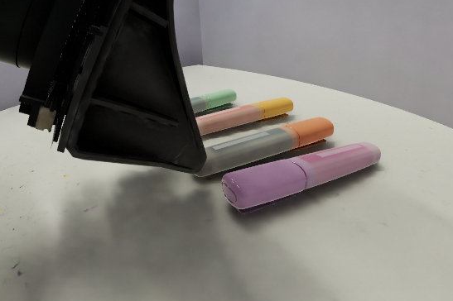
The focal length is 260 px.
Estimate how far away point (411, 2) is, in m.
0.213
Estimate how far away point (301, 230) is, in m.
0.116
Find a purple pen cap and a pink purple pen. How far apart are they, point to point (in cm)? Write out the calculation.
Purple pen cap: at (268, 181), depth ≈ 12.4 cm
Pink purple pen: at (320, 163), depth ≈ 13.5 cm
Difference in the image plane ≈ 3.5 cm
Depth difference = 13.5 - 12.4 = 1.1 cm
Distance = √(difference in the image plane² + depth difference²) = √(3.5² + 1.1²) = 3.7 cm
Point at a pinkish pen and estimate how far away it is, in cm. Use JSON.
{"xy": [230, 116], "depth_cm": 22.8}
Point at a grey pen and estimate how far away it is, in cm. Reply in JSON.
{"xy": [219, 160], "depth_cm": 16.2}
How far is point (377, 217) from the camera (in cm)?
11.4
